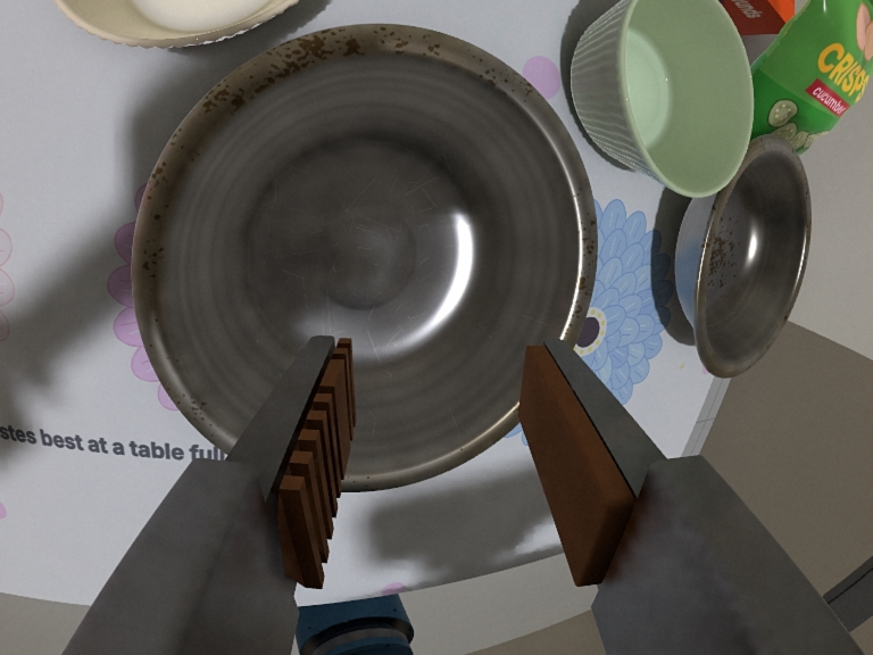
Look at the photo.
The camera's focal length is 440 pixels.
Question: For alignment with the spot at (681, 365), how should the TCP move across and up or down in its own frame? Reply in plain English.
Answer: The sideways and vertical offset from the gripper's axis to the spot at (681, 365) is 21.9 cm right and 12.0 cm down.

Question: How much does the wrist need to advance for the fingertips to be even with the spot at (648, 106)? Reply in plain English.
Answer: Measured along the approach axis, the fingertips are short of the spot at (648, 106) by 19.4 cm.

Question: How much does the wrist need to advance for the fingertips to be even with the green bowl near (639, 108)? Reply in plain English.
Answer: Measured along the approach axis, the fingertips are short of the green bowl near (639, 108) by 19.1 cm.

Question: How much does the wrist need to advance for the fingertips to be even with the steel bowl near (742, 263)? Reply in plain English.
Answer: Measured along the approach axis, the fingertips are short of the steel bowl near (742, 263) by 24.9 cm.

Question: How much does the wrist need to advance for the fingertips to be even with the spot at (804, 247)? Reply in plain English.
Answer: Measured along the approach axis, the fingertips are short of the spot at (804, 247) by 21.4 cm.

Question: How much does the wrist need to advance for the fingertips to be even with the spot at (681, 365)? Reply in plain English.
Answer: Measured along the approach axis, the fingertips are short of the spot at (681, 365) by 23.3 cm.

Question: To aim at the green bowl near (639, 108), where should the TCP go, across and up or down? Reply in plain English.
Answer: For the TCP to aim directly at the green bowl near (639, 108), the required in-plane correction is 13.0 cm right and 7.7 cm up.

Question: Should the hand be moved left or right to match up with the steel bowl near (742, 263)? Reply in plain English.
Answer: In the photo, the steel bowl near (742, 263) is found to the right of the gripper.

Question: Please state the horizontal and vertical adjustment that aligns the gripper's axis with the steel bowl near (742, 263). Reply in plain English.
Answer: The in-plane displacement from the gripper axis to the steel bowl near (742, 263) amounts to 28.0 cm right and 3.1 cm down.

